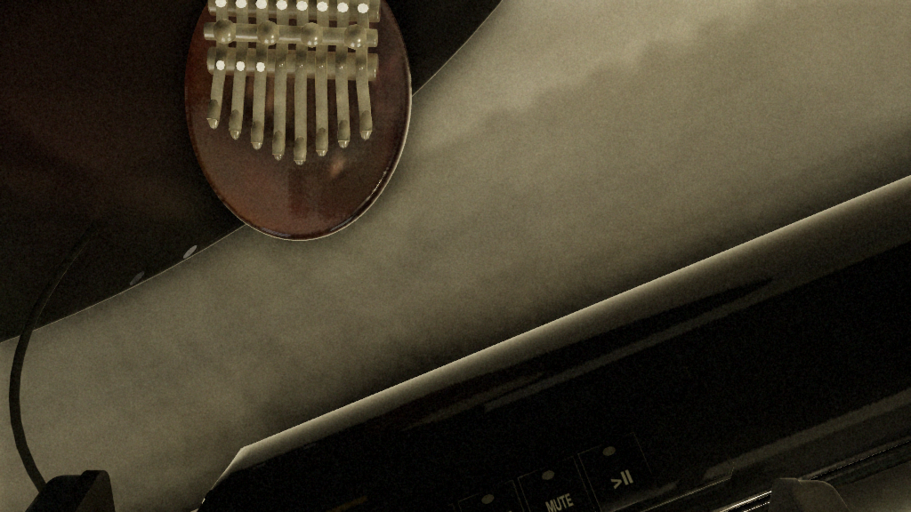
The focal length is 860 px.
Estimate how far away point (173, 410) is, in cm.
25.4
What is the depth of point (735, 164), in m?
0.24
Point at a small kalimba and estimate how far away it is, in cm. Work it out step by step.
Position in the image: (273, 87)
Edge pixels: (186, 120), (410, 120)
Apparent size = 410 - 186 = 224 px
Real size ≈ 5.6 cm
Depth = focal length · real size / apparent size = 860 · 5.6 / 224 = 21.5 cm
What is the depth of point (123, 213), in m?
0.23
